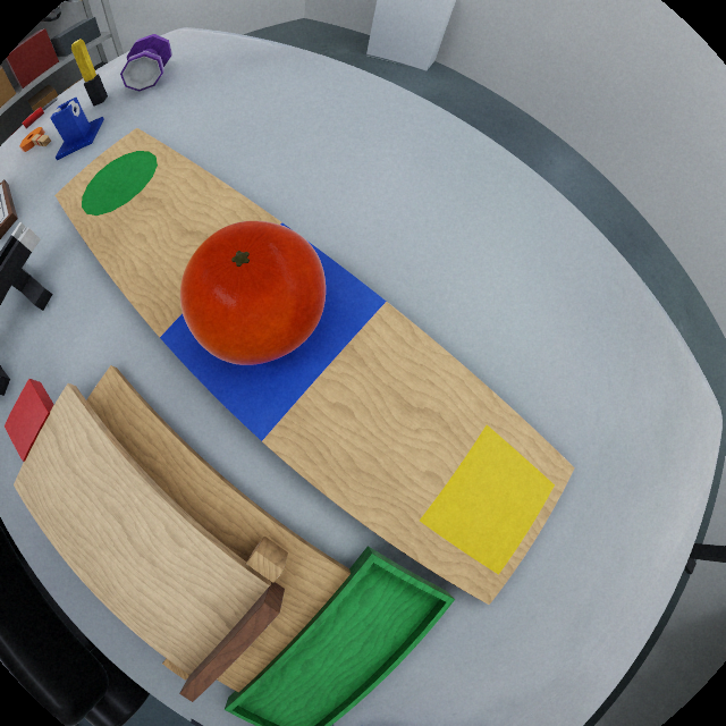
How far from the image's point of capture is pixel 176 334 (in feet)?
0.563

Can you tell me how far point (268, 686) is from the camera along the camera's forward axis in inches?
4.87

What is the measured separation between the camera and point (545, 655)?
0.503 ft

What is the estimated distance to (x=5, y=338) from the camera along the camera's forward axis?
155 mm

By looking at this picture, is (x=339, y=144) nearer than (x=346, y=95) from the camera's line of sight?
Yes

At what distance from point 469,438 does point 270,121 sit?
12.68 inches

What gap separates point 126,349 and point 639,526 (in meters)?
0.437

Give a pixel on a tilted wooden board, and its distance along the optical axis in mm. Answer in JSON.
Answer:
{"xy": [77, 466], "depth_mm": 117}

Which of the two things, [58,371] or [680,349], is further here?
[680,349]

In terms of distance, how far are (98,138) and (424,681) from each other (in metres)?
0.596

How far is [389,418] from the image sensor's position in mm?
177

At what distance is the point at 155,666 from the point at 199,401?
7.87 inches

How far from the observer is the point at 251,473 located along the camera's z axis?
0.169 m

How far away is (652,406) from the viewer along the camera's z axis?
22.4cm

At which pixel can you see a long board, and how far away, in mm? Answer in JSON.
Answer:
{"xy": [141, 221], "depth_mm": 187}

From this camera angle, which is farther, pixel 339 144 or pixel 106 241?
pixel 339 144

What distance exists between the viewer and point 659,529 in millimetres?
193

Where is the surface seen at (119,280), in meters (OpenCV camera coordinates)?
(-0.167, -0.057, 0.174)

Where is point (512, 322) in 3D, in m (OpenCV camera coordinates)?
(0.109, -0.029, 0.218)
